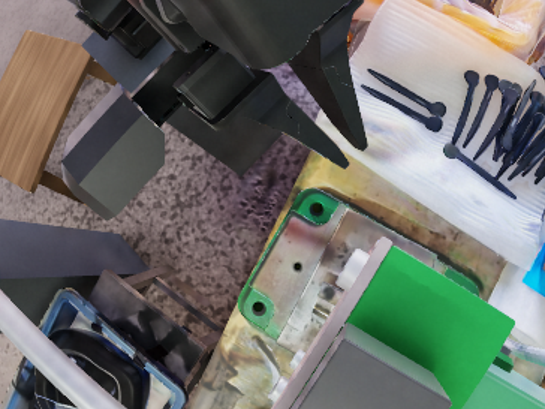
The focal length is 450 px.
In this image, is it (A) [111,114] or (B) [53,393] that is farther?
(B) [53,393]

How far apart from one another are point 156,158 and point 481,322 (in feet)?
0.381

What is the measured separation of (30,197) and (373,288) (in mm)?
1306

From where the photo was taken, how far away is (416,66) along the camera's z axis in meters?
0.478

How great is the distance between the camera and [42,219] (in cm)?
116.6

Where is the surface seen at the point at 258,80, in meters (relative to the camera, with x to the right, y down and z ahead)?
(-0.005, -0.046, 0.164)

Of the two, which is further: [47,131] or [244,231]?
[244,231]

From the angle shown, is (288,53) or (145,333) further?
(145,333)

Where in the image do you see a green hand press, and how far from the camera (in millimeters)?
(437, 375), 92 millimeters

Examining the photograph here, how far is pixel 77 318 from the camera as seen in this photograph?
754 millimetres

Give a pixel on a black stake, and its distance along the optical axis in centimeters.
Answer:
(448, 152), 44.6 centimeters

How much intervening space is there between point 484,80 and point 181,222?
0.793 meters

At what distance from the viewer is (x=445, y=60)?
46.9 cm

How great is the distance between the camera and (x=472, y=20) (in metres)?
0.444

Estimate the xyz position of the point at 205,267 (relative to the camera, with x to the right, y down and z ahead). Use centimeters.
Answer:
(-15.9, 14.8, 105.7)

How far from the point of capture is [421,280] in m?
0.096

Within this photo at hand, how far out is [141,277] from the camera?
35.71 inches

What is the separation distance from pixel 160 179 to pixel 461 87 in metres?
0.807

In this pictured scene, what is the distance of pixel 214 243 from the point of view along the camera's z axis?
1.060 meters

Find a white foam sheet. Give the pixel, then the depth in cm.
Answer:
(396,47), 47.3 cm
